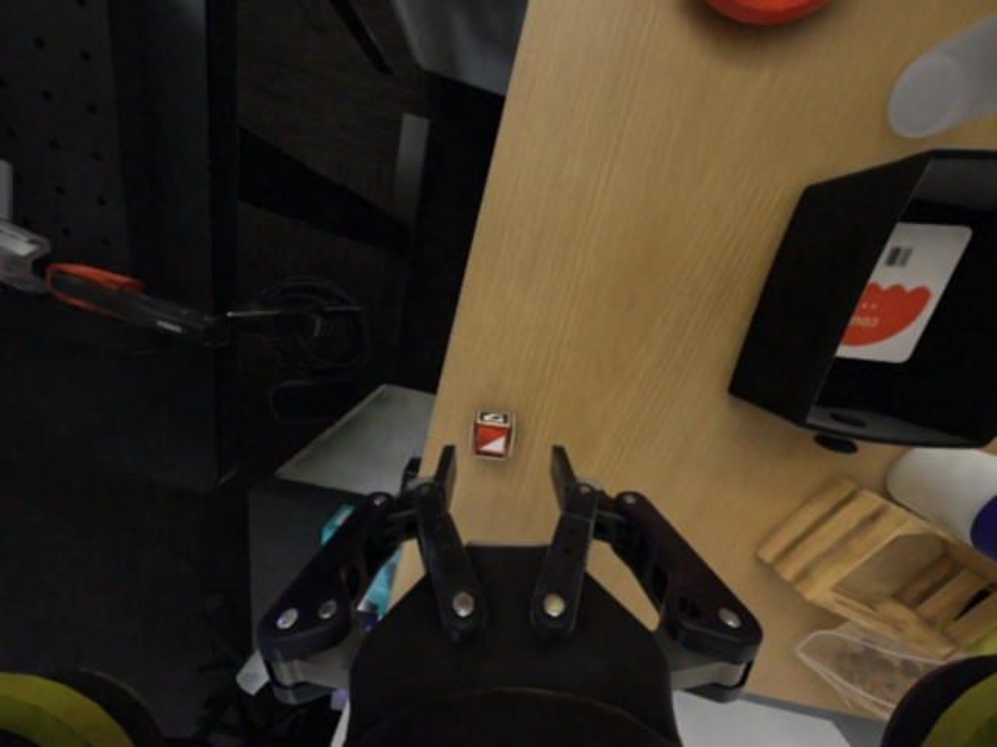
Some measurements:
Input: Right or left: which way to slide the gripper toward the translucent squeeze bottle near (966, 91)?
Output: right
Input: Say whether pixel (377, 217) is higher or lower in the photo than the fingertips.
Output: higher
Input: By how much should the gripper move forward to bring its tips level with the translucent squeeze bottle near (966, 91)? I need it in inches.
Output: about 1.8 inches
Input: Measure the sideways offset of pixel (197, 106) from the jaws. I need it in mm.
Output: left: 191 millimetres
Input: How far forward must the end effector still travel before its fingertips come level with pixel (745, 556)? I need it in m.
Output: about 0.081 metres
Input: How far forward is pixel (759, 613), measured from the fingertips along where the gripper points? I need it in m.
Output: about 0.080 metres
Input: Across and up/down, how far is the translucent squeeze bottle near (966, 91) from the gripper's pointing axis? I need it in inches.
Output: right: 10.4 inches and up: 8.2 inches
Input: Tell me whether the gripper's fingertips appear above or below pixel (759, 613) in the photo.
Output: above
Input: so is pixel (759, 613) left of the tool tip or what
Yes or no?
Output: no
